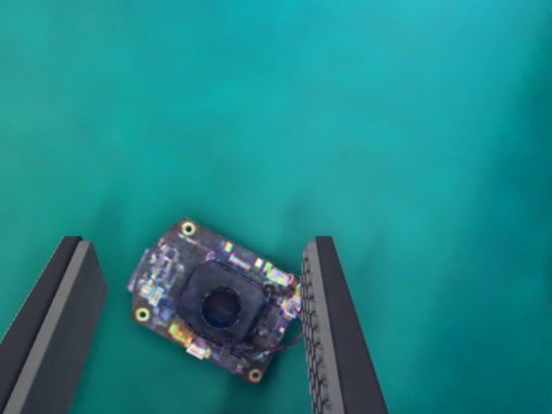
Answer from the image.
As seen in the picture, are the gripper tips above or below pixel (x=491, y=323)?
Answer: above
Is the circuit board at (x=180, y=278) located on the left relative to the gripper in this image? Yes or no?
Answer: yes
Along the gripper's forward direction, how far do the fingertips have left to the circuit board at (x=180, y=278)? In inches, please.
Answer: 0.4 in
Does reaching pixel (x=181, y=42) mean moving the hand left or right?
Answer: left
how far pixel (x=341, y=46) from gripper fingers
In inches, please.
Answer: 3.4 in
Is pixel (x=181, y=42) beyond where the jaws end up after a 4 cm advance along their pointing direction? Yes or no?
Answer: yes
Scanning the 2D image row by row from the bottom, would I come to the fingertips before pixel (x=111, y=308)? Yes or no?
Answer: no
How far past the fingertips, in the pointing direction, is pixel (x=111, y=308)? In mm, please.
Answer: 7 mm
